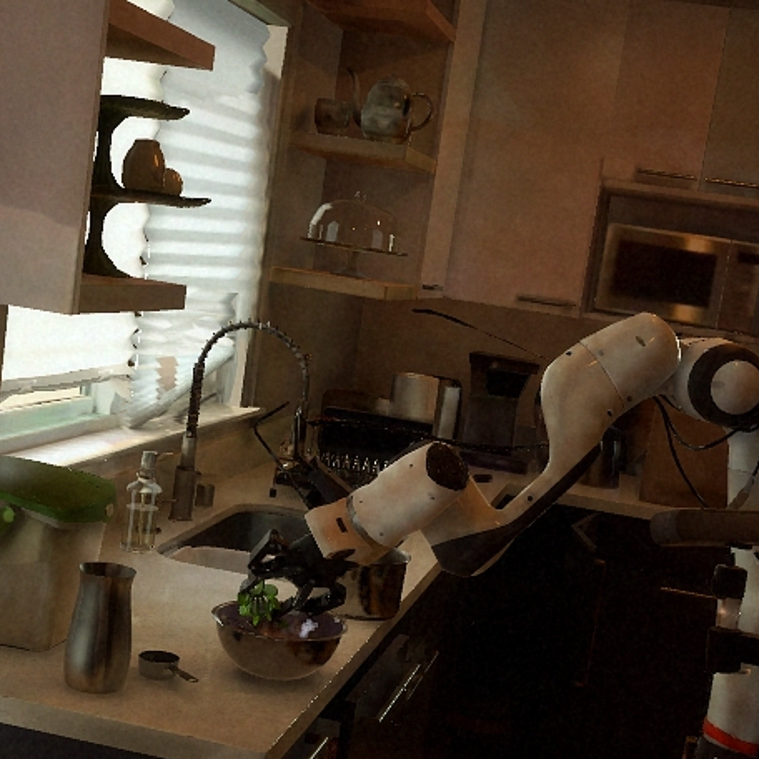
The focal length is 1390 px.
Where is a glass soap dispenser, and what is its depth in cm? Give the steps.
Location: (148, 506)
Opposite edges: (133, 552), (153, 451)
Size in the image = √((153 − 133)² + (552 − 451)²) = 103 px
Actual size ≈ 19.3 cm
Distance from the camera = focal length × actual size ÷ size in the image = 1390 × 19.3 ÷ 103 = 260.5 cm
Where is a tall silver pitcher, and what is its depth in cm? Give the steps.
Location: (95, 631)
Opposite edges: (95, 693), (102, 562)
Size in the image = √((102 − 95)² + (693 − 562)²) = 131 px
Actual size ≈ 17.4 cm
Distance from the camera = focal length × actual size ÷ size in the image = 1390 × 17.4 ÷ 131 = 184.6 cm
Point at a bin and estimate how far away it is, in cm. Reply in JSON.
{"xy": [4, 523], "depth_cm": 188.6}
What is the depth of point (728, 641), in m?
1.272
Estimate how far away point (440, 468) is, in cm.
170.1
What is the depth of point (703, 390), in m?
1.750
